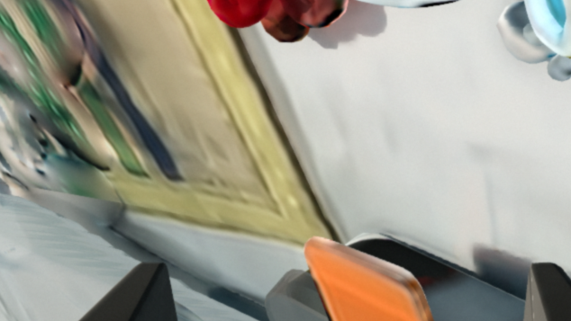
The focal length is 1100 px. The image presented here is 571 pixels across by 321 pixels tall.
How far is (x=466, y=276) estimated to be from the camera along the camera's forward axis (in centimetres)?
33.0

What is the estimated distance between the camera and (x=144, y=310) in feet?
0.364

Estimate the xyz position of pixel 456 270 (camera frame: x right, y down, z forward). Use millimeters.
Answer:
(52, 34, 334)

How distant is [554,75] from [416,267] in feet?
0.359

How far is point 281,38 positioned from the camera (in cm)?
29.9

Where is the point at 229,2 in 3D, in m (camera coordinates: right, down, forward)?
(-0.014, -0.040, 0.286)

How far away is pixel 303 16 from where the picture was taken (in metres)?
0.284

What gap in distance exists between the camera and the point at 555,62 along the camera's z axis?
238 mm

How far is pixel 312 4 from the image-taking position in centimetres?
28.3

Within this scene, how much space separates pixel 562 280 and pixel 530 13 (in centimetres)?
9.0

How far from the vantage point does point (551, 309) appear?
104 mm

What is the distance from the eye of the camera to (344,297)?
0.297 m

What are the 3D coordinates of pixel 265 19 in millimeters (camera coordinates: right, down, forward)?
(-5, -38, 298)

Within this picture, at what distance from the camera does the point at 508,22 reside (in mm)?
247

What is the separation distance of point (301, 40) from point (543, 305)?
0.201 metres
